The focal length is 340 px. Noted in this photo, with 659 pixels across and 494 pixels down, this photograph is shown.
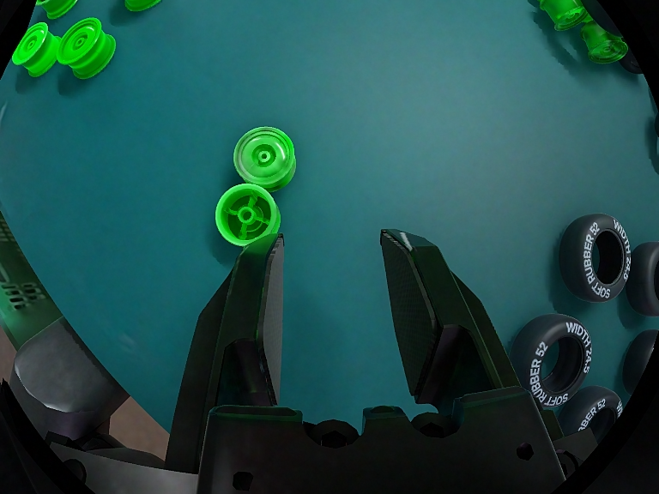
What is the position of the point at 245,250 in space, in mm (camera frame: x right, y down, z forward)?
(-21, 1, 83)

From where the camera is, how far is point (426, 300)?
65 mm

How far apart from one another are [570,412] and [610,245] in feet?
0.334

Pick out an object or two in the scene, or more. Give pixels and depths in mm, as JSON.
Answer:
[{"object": "small green hub", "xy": [268, 146], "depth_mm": 142}, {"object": "black rubber tire", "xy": [569, 256], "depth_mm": 147}]

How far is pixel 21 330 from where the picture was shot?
1.489 feet

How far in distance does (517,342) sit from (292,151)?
0.466 feet

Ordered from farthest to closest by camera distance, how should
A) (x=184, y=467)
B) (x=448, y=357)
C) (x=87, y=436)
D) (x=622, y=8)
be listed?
(x=87, y=436) → (x=448, y=357) → (x=184, y=467) → (x=622, y=8)

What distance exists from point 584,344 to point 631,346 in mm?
74

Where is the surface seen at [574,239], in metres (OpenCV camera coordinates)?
(0.128, -0.004, 0.145)

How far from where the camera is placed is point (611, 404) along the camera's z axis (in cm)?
13.6

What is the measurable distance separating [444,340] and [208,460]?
0.157 feet

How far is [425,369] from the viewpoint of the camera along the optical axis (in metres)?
0.067

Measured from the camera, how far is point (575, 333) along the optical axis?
0.136 m

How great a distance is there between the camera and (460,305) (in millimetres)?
62

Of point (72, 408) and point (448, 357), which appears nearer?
point (448, 357)

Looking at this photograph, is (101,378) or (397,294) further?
(101,378)

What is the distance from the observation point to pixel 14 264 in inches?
21.61

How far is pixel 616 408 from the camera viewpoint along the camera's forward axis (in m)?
0.136
